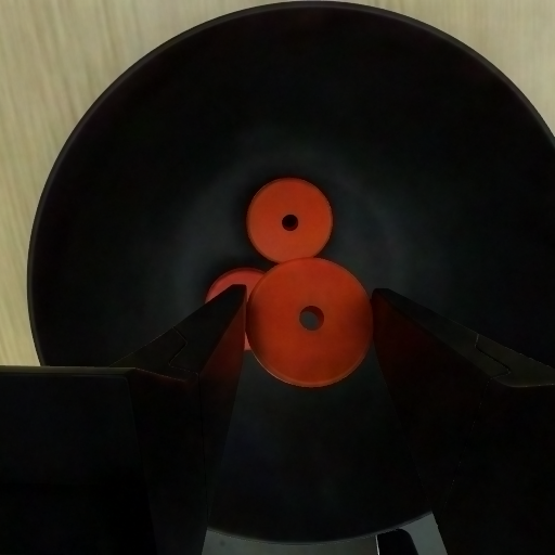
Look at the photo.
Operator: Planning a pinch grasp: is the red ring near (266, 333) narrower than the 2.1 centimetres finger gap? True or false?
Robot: false
